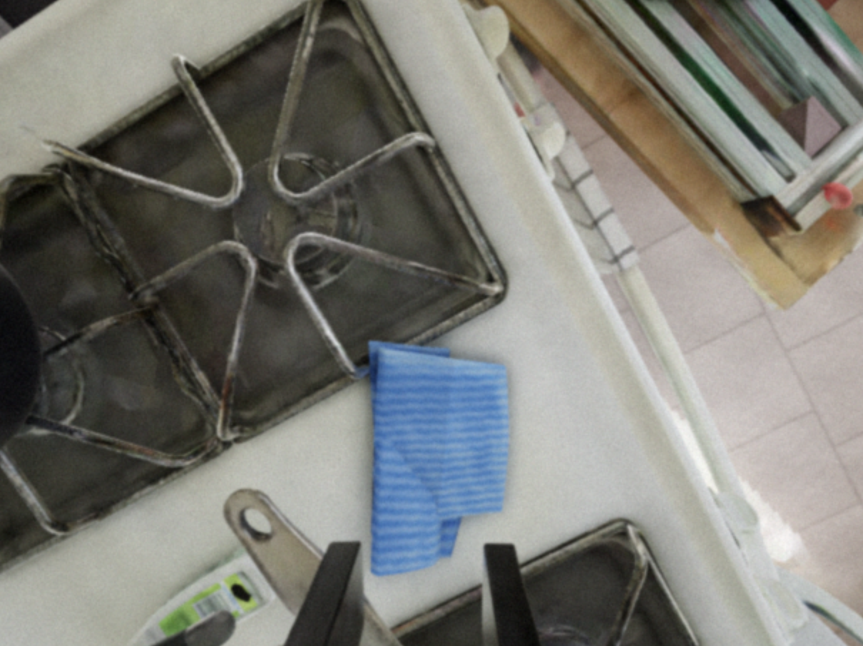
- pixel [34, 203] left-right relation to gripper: Left.
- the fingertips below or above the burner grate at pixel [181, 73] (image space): Below.
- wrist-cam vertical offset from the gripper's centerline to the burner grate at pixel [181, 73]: 180 mm up.
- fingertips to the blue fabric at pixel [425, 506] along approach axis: 183 mm.
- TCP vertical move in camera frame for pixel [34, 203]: Up.
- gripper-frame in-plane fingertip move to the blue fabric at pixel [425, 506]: 7 mm left and 84 mm down.
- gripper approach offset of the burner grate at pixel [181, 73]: 167 mm.
